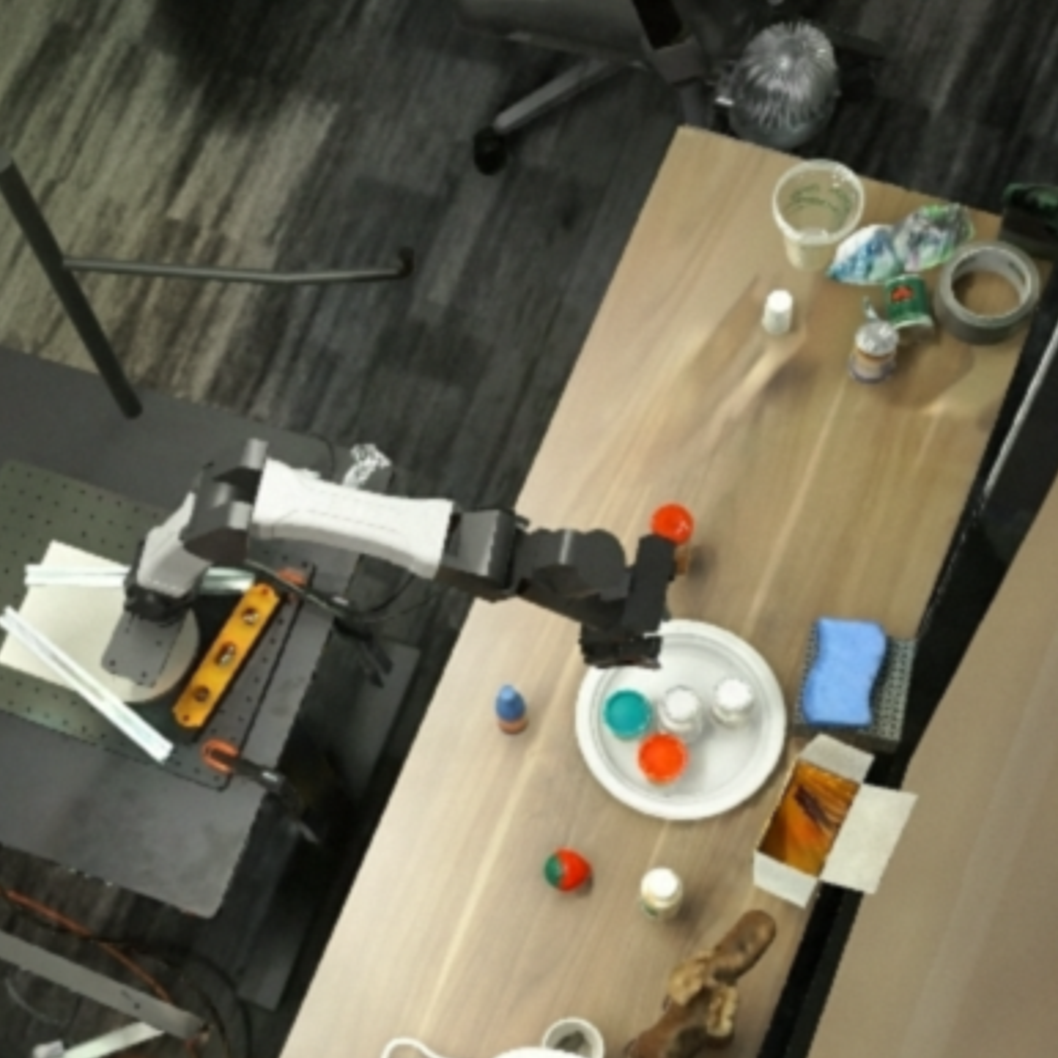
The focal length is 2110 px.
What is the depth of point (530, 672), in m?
2.30
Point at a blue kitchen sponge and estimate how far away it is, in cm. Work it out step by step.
Pixel: (845, 648)
Edges: (833, 726), (853, 622)
Size in the image = √((853 − 833)² + (726 − 622)²) = 106 px
Real size ≈ 11.1 cm
Depth = focal length × real size / size in the image = 2110 × 11.1 / 106 = 221.0 cm
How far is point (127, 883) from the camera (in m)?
2.47
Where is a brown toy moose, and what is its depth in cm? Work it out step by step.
Pixel: (694, 1004)
Edges: (671, 975), (734, 1015)
Size in the image = √((734 − 671)² + (1015 − 975)²) = 75 px
Real size ≈ 7.0 cm
Depth = focal length × real size / size in the image = 2110 × 7.0 / 75 = 196.9 cm
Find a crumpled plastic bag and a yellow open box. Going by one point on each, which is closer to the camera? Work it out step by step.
Crumpled plastic bag: at (903, 242), depth ≈ 234.1 cm
Yellow open box: at (867, 809), depth ≈ 210.5 cm
Depths: 210.5 < 234.1
Closer: yellow open box
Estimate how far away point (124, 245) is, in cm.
377.0
